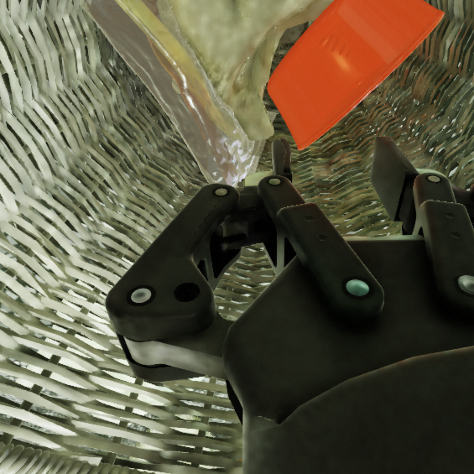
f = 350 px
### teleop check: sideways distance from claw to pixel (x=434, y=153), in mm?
right 74

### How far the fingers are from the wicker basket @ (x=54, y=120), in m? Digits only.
0.132

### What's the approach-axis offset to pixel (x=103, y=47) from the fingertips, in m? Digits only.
0.068

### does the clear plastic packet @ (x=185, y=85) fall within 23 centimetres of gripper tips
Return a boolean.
true

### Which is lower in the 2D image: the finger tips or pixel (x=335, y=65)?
the finger tips

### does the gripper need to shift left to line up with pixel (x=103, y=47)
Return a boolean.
true

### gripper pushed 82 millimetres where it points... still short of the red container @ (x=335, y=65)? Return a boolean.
false

